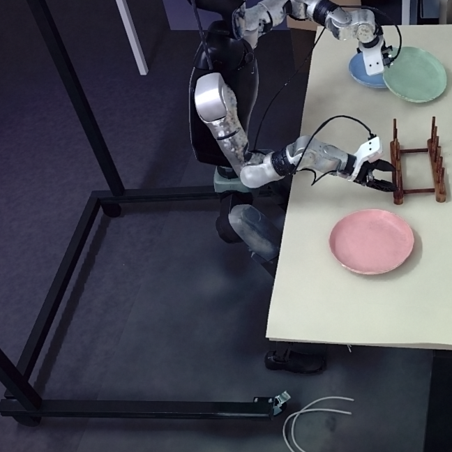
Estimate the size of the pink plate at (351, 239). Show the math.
Actual span ≈ 19.2 cm
Opposite edges: (328, 241), (414, 241)
Span in pixels = 414 - 328 = 86 px
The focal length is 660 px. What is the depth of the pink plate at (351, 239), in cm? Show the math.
Distance from the camera = focal length × actual span / span in pixels = 660 × 19.2 / 86 = 147.3 cm
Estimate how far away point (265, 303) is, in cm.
241.3
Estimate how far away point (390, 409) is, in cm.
209.6
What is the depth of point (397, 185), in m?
1.548
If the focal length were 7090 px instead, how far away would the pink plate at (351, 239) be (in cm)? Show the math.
Distance from the camera = focal length × actual span / span in pixels = 7090 × 19.2 / 86 = 1582.9 cm
